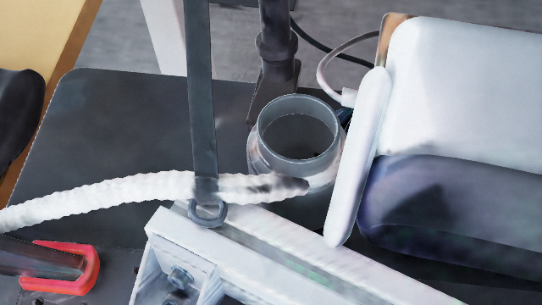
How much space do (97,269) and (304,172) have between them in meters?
0.131

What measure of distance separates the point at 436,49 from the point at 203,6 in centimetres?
12.3

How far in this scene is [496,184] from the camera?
1.074 ft

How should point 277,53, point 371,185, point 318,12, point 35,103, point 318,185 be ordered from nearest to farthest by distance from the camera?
point 371,185 → point 318,185 → point 277,53 → point 35,103 → point 318,12

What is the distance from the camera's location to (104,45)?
5.190ft

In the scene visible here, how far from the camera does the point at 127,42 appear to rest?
1.583 meters

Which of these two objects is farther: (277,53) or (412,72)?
(277,53)

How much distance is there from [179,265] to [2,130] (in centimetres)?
22.6

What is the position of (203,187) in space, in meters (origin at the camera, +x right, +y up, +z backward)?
(-0.035, -0.018, -0.358)

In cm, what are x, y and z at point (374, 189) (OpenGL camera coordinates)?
(5.2, -1.8, -34.2)

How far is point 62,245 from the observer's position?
39.2 cm

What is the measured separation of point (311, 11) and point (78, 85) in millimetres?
1178

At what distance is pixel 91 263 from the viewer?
1.264ft

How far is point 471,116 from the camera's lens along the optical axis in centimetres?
33.8

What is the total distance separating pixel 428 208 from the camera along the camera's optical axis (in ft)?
1.082

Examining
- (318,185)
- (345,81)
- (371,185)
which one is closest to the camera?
(371,185)

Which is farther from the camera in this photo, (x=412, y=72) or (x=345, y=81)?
(x=345, y=81)

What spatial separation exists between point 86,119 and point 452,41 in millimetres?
250

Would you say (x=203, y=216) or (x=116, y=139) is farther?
(x=116, y=139)

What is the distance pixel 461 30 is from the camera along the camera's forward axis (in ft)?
1.160

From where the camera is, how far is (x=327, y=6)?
1612 millimetres

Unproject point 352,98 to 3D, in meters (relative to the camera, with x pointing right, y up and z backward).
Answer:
(0.045, 0.030, -0.379)

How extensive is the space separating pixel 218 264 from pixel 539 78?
0.609ft
